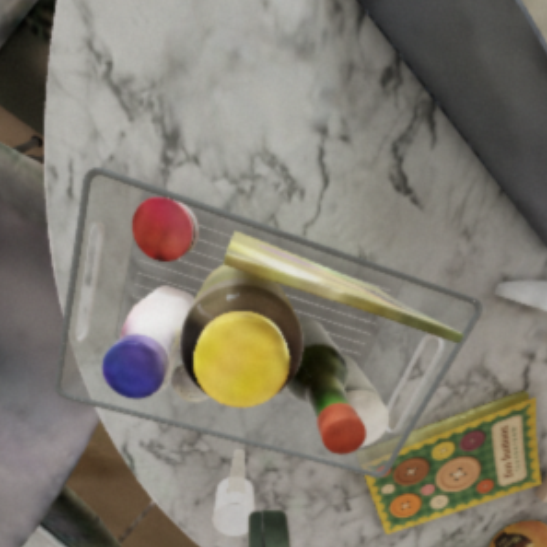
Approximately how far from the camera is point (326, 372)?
258 millimetres

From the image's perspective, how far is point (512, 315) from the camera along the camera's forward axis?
39.6 cm

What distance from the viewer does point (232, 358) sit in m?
0.209

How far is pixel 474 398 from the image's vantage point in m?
0.403

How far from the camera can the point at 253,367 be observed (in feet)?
0.690

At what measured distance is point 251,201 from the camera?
36.6 cm

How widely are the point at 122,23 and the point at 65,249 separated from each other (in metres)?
0.170

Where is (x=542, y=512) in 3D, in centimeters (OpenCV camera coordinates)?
(34.0, 31.2, 42.8)

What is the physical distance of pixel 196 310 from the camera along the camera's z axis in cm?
23.0

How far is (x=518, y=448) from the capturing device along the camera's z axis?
40.1cm

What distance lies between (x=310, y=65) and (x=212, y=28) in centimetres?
7.6

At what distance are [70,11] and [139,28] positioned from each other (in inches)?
1.90

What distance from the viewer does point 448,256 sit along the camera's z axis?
385 mm

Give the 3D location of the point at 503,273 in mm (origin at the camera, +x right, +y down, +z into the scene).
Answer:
(213, 19, 391)

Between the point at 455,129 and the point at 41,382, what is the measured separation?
0.706m

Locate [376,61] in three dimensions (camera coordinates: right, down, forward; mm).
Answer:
(75, -136, 365)
